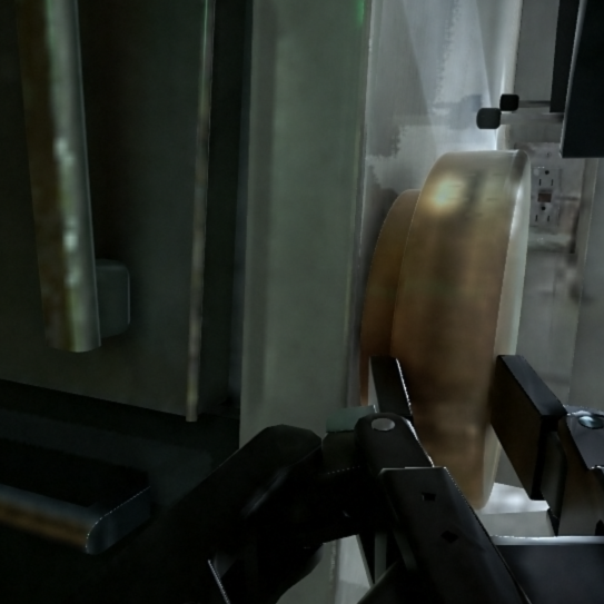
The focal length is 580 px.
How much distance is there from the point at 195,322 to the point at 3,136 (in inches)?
4.15

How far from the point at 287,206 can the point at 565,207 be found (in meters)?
0.637

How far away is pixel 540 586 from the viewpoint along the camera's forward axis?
0.077 metres

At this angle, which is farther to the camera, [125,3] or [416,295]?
[125,3]

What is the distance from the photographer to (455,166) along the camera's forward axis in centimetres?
17.2

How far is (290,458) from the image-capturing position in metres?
0.104

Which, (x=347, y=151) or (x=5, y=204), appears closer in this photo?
(x=347, y=151)

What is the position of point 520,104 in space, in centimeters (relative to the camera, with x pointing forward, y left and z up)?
(46.4, -17.4, 15.8)

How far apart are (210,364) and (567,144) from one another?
281 millimetres

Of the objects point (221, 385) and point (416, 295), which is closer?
point (416, 295)

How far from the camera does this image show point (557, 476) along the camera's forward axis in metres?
0.116

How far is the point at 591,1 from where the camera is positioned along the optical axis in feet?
0.921

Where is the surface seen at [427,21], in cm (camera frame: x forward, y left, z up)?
(22.1, -4.8, 10.6)

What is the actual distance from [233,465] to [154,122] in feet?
0.440

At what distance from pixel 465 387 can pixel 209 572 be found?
0.293 ft

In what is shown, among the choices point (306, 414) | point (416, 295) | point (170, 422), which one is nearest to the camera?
point (416, 295)

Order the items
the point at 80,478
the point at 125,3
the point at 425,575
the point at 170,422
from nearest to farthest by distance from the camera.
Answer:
the point at 425,575 → the point at 125,3 → the point at 170,422 → the point at 80,478

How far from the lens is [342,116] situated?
0.162 metres

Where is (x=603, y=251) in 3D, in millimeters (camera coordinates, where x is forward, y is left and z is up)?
(717, -378, 63)

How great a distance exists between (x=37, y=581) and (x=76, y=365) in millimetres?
110

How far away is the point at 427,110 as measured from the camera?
238mm

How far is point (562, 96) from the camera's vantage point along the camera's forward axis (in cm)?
42.8

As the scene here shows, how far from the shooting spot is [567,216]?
0.708 metres
